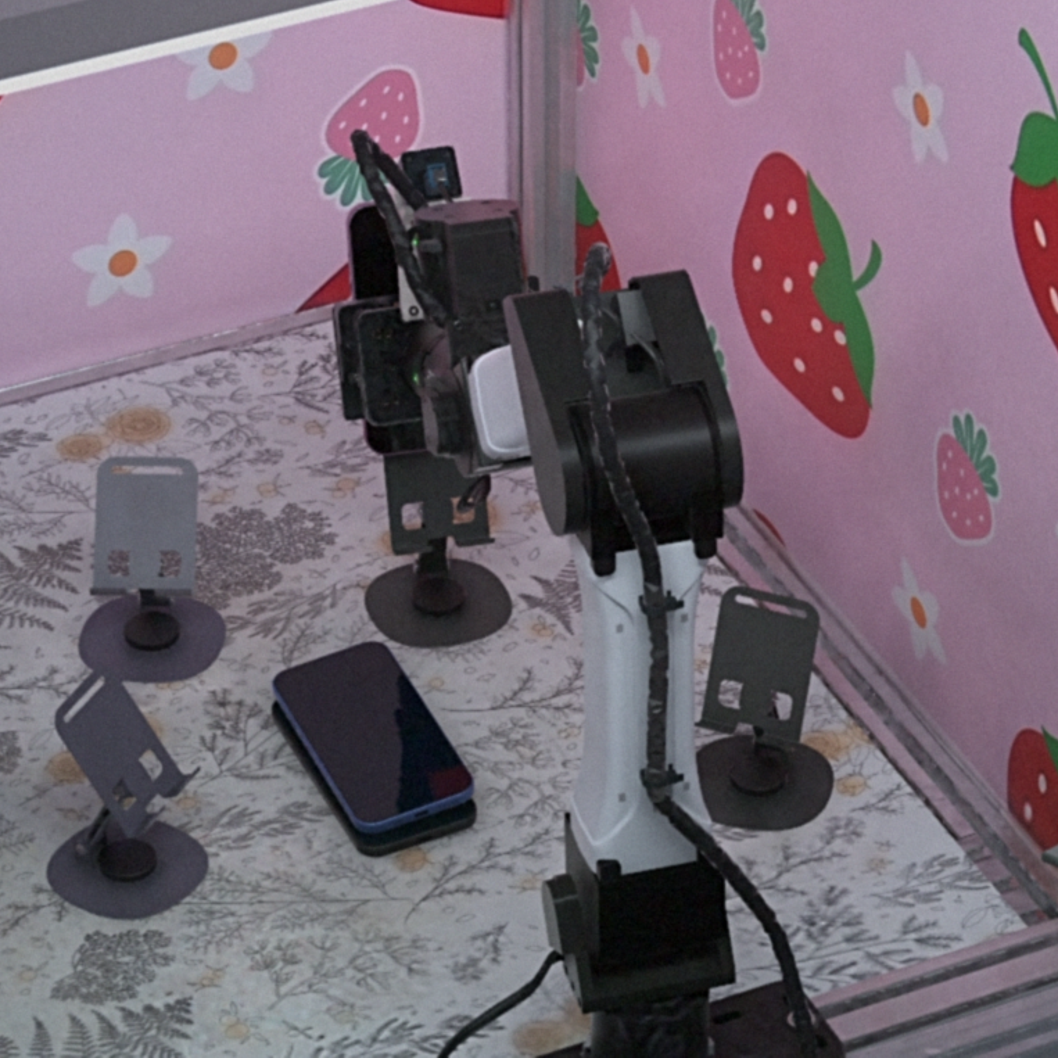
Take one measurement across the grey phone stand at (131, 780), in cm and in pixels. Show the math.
Physical size ~ 11.6 cm
Endpoints: (124, 919), (136, 704)
Apparent size = sqrt((136 - 124)**2 + (919 - 704)**2) = 215 px
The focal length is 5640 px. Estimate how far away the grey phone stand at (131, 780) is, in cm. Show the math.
Distance from the camera = focal length * physical size / apparent size = 5640 * 11.6 / 215 = 304.3 cm
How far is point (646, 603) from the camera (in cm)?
274.1
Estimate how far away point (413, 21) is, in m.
3.50
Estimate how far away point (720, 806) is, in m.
3.14
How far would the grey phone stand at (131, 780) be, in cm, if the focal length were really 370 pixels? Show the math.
Distance from the camera = focal length * physical size / apparent size = 370 * 11.6 / 215 = 20.0 cm
